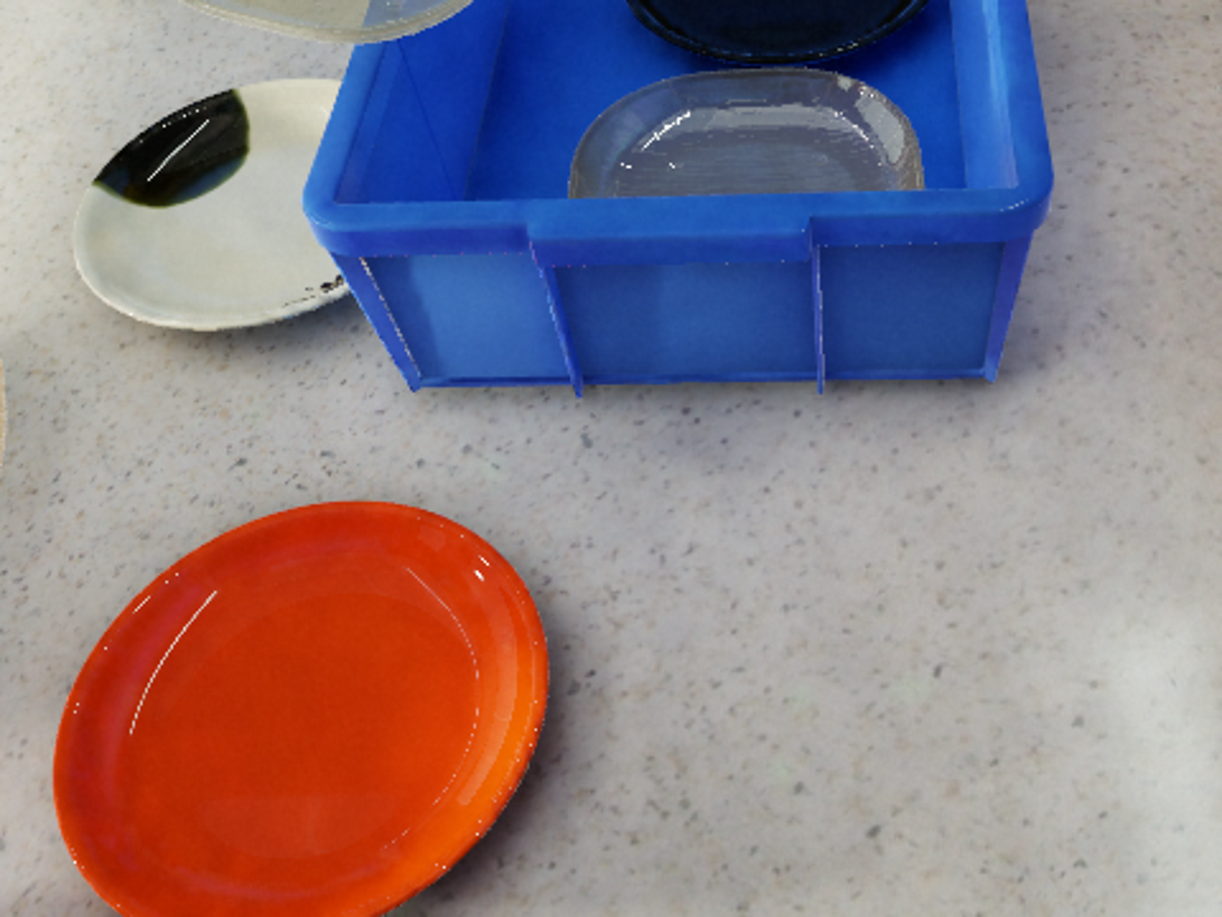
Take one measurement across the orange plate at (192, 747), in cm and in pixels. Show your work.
Actual size ≈ 15.1 cm
Edges: (64, 708), (544, 708)
Size in the image = 544 − 64 = 480 px
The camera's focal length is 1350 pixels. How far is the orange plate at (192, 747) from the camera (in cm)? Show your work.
Depth = focal length × actual size ÷ size in the image = 1350 × 15.1 ÷ 480 = 42.5 cm
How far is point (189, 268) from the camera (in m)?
0.558
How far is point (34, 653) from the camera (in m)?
0.456
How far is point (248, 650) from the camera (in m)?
0.447
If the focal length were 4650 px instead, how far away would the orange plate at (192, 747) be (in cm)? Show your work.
Depth = focal length × actual size ÷ size in the image = 4650 × 15.1 ÷ 480 = 146.3 cm
